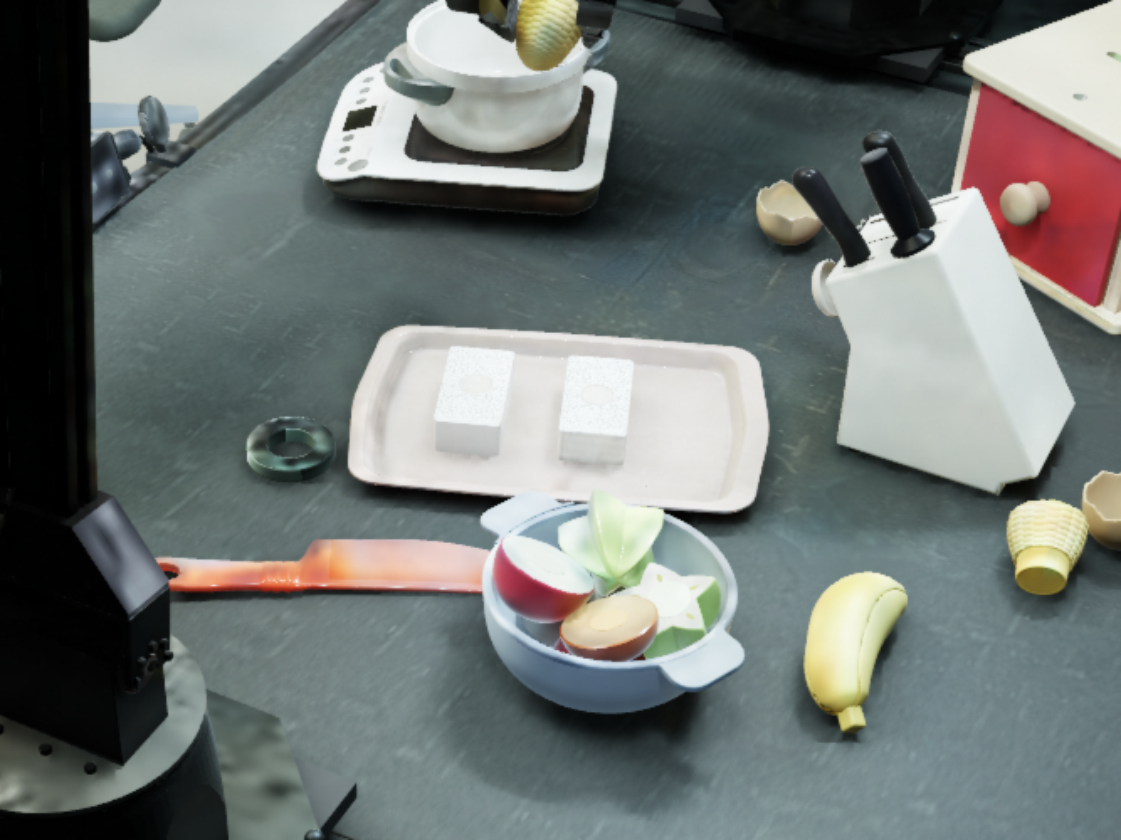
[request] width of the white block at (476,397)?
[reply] It measures about 4.1 centimeters.
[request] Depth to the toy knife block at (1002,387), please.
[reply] The depth is 109.5 centimeters.
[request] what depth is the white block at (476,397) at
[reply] Roughly 116.7 centimeters.
